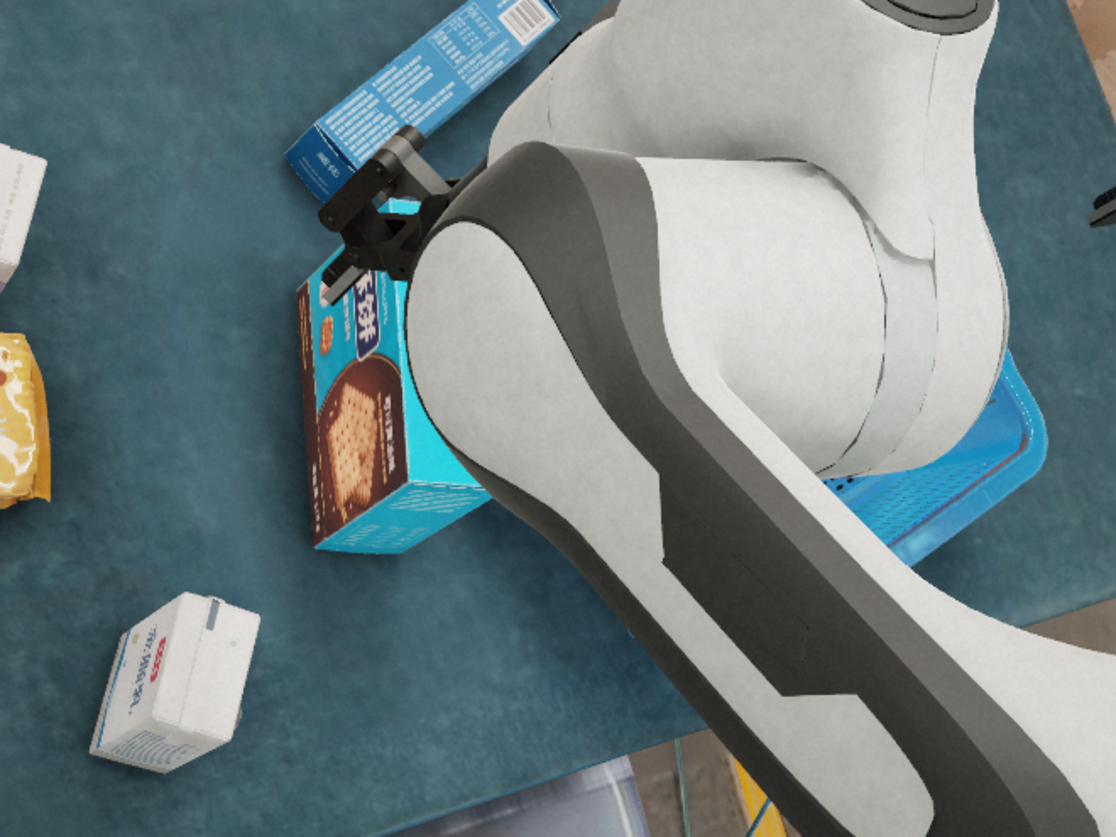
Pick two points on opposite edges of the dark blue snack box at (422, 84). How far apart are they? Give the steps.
True size ~ 4.9 cm
Edge pixels: (399, 55), (448, 118)
Size in pixels = sqrt((448 - 399)**2 + (118 - 55)**2) = 80 px
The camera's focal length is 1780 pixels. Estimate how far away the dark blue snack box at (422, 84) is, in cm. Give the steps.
Distance = focal length * true size / size in pixels = 1780 * 4.9 / 80 = 109.0 cm
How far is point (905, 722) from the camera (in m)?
0.38
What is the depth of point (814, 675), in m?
0.39
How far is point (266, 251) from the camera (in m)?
1.07
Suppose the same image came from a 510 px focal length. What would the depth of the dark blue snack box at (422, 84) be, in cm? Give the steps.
Distance = focal length * true size / size in pixels = 510 * 4.9 / 80 = 31.2 cm
